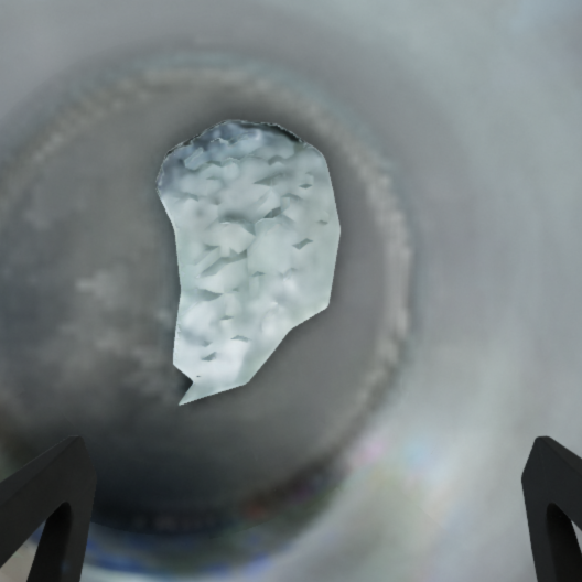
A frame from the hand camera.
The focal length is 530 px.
### Determine whether the point at (x=42, y=509) is positioned at a distance of less than 3 cm from the camera. Yes or no?
No.

### Distance of the point at (x=475, y=542) from the lens? I need it in cm.
21.8

### Tell me if the point at (x=130, y=435) is beyond 10 cm from the camera. Yes or no?
Yes.

### Depth of the point at (x=121, y=224) from the viewer? I need it in cm.
27.2

### Camera-to-point at (x=51, y=148) range? I need it in cm.
25.3

### Based on this photo, what's the distance between the point at (x=121, y=224) and the point at (x=207, y=212)? I need it in cm.
5.1

### Depth estimate for the point at (x=207, y=212), please. I need it in cm.
25.8

